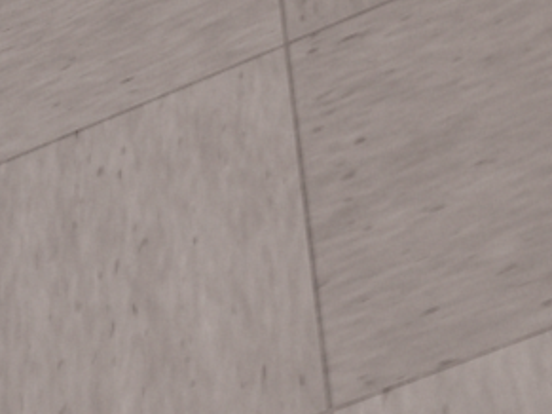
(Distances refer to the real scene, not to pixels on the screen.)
Operator: What distance is there between the point at [274, 19] and the point at [55, 378]?
Robot: 0.28 m
Operator: What distance is there between the point at [167, 75] and the point at [249, 0]?
Robot: 0.07 m
Operator: What distance is there between the point at [71, 357] and the point at [145, 293]?
Robot: 0.06 m
